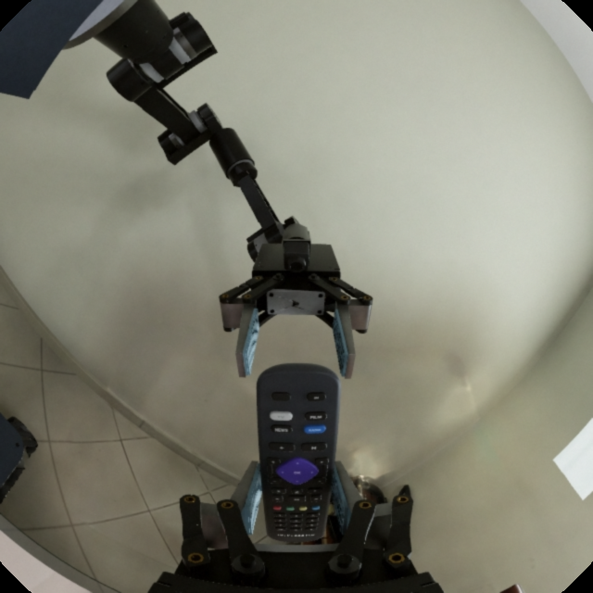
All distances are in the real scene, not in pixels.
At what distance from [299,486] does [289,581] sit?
103mm

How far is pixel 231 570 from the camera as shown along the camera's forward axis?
65mm

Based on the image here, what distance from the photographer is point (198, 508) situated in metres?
0.100

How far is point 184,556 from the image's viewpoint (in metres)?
0.064

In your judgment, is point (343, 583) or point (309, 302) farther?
point (309, 302)

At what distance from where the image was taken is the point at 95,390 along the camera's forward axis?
943 millimetres

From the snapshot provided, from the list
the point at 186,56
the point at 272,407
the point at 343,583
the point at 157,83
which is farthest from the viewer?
the point at 157,83

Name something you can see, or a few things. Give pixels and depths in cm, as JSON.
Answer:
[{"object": "black remote control", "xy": [294, 501], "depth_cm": 16.1}]

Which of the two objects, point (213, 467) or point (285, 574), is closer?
point (285, 574)

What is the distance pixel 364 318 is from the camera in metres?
0.239

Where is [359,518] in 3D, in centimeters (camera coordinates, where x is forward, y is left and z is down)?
(9.5, -2.9, 10.2)

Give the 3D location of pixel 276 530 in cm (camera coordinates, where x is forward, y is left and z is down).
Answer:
(17.6, 1.7, 20.3)

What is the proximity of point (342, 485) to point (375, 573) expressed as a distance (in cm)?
7.7

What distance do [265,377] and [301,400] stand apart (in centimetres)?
2.4

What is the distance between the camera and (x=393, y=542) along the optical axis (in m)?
0.076

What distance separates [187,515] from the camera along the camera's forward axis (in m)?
0.092

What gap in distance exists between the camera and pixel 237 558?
0.220ft

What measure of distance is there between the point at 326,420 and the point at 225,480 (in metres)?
1.323
